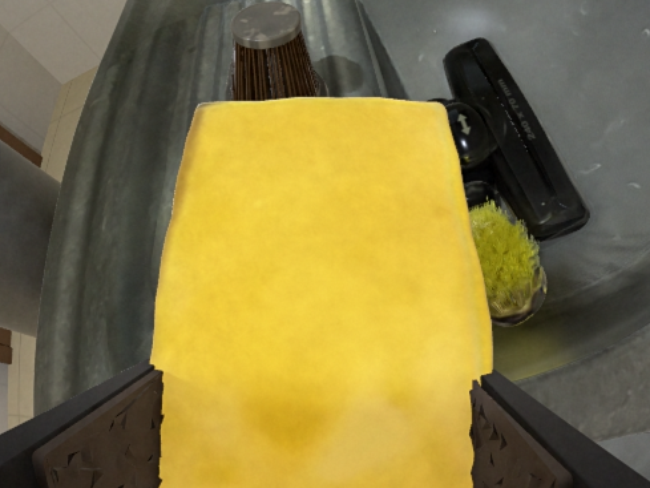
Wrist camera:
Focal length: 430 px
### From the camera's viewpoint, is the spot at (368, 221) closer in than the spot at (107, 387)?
No

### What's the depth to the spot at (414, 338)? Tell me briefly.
Around 81 mm.

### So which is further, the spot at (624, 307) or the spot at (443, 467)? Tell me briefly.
Farther: the spot at (624, 307)

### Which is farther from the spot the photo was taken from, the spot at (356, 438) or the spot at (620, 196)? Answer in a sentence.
The spot at (620, 196) is the farther one.

